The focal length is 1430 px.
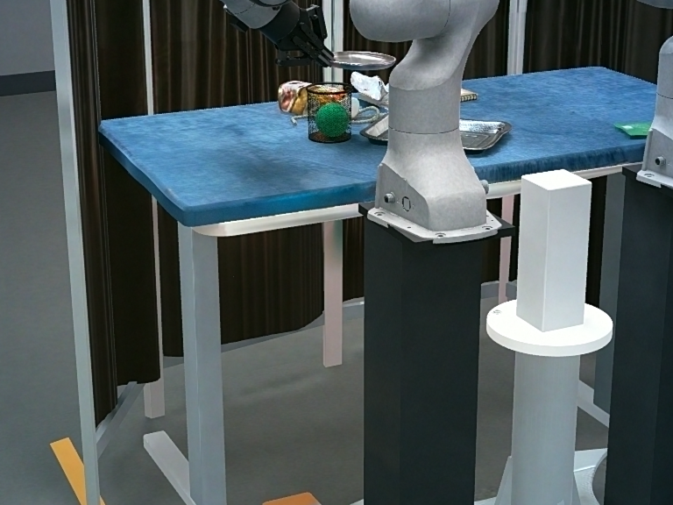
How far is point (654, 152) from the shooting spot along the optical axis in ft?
7.881

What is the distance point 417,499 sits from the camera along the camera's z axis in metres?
2.348

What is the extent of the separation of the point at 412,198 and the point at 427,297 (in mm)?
171

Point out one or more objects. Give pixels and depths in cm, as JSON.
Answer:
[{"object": "round dish", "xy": [343, 59], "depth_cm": 263.1}, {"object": "black mesh pen cup", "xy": [316, 138], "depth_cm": 267.0}, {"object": "white snack bag", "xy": [377, 88], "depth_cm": 288.1}, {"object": "green packet", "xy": [638, 131], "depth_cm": 270.0}]

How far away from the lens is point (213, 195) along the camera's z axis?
7.742 feet

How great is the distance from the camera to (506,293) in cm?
364.7

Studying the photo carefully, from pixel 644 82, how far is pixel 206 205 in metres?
1.215

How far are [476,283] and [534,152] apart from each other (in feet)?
1.395

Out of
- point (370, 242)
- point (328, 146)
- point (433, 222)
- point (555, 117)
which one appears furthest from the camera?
point (555, 117)

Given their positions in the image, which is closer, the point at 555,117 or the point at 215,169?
the point at 215,169

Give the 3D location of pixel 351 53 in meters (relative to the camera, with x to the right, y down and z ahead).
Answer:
(0.028, -0.369, 2.642)

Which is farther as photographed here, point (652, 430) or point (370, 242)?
point (652, 430)

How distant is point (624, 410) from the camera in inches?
102.21

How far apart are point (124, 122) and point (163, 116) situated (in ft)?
0.277

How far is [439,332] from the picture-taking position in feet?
7.418

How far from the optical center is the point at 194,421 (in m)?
2.756

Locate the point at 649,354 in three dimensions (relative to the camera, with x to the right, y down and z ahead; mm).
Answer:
(547, 178, 2496)

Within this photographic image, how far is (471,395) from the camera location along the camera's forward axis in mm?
2326
